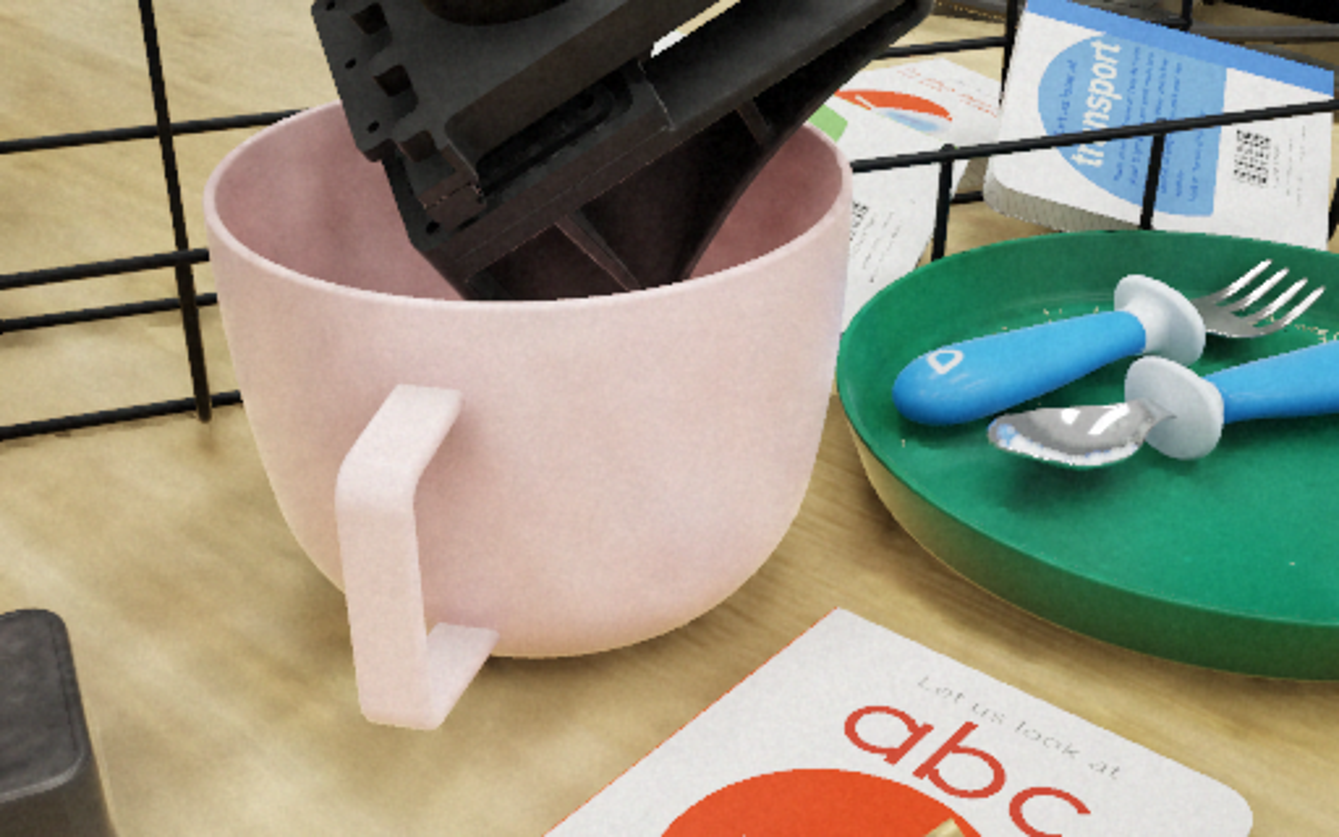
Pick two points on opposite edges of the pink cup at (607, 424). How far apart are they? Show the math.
True size ≈ 10.9 cm
Opposite edges: (246, 408), (821, 434)
Apparent size = √((821 - 246)² + (434 - 408)²) = 576 px
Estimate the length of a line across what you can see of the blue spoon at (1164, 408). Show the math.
True size ≈ 2.3 cm
Opposite edges: (1160, 358), (1169, 457)
Apparent size = √((1169 - 1160)² + (457 - 358)²) = 99 px
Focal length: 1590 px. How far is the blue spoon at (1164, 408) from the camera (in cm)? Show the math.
Distance from the camera = focal length × true size / apparent size = 1590 × 2.3 / 99 = 36.9 cm
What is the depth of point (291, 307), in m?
0.272
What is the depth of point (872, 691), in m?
0.292
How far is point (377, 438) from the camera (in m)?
0.254
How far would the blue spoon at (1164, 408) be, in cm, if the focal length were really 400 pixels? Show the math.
Distance from the camera = focal length × true size / apparent size = 400 × 2.3 / 99 = 9.3 cm
